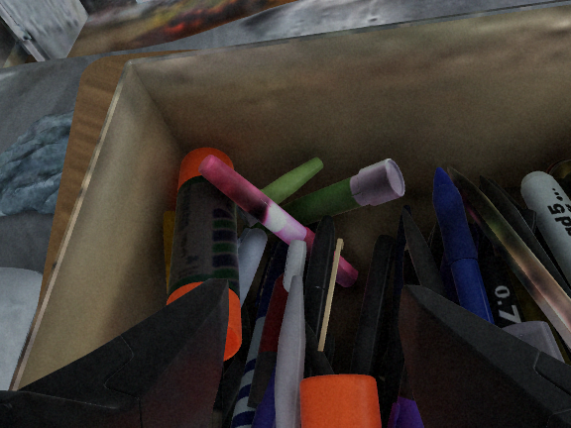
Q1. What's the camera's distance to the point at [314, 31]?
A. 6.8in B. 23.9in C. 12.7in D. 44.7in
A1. D. 44.7in

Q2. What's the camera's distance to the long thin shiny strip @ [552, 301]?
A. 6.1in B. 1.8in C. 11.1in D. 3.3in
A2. A. 6.1in

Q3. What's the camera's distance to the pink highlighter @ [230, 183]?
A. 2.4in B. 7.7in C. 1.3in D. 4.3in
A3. B. 7.7in

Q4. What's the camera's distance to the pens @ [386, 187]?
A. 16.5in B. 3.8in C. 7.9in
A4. C. 7.9in

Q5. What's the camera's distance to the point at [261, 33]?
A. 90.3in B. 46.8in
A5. B. 46.8in

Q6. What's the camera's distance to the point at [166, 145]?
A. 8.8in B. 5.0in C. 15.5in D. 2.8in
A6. A. 8.8in

